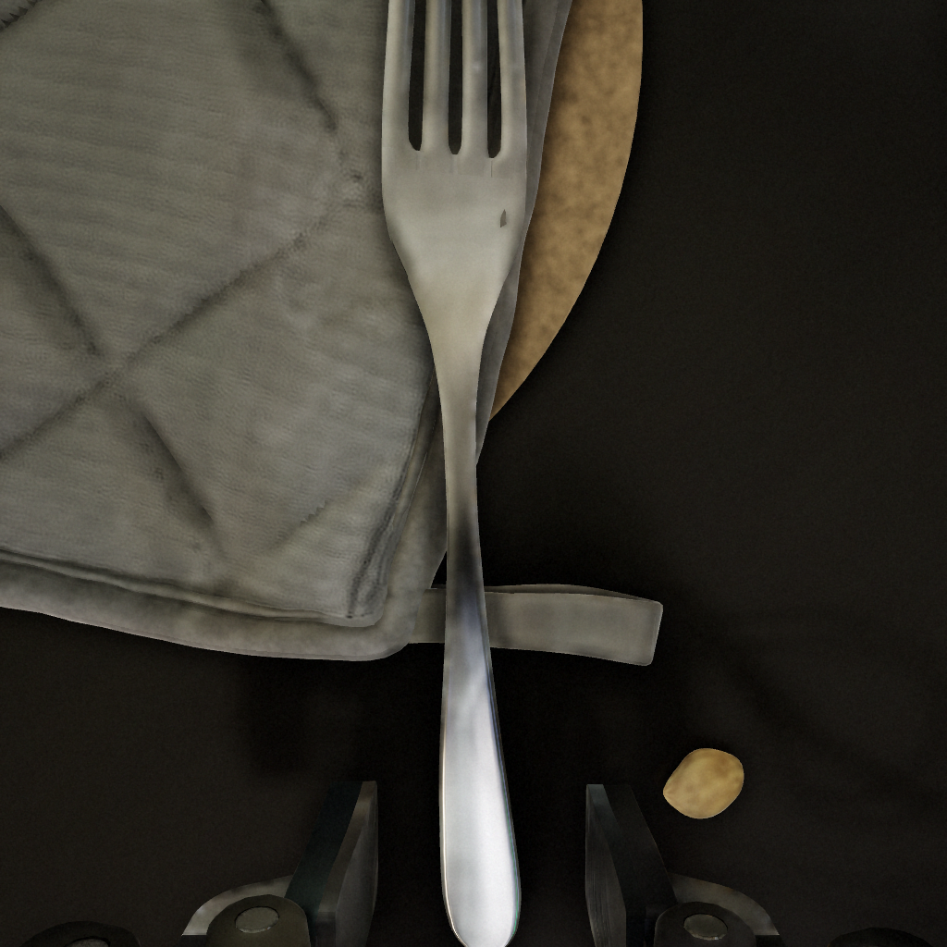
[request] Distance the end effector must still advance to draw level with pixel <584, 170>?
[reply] 1.1 cm
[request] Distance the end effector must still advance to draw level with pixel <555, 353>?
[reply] 1.9 cm
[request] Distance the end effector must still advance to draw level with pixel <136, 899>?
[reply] 1.0 cm
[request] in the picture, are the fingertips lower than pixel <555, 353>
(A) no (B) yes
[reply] (B)
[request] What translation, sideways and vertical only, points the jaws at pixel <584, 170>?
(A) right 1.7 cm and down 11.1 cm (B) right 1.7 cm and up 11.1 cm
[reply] (B)
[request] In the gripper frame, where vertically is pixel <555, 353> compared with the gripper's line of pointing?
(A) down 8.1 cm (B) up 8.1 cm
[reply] (B)
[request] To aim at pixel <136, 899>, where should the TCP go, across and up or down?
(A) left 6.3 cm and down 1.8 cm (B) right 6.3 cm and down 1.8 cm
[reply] (A)
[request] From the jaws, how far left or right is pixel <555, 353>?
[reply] right 1.3 cm
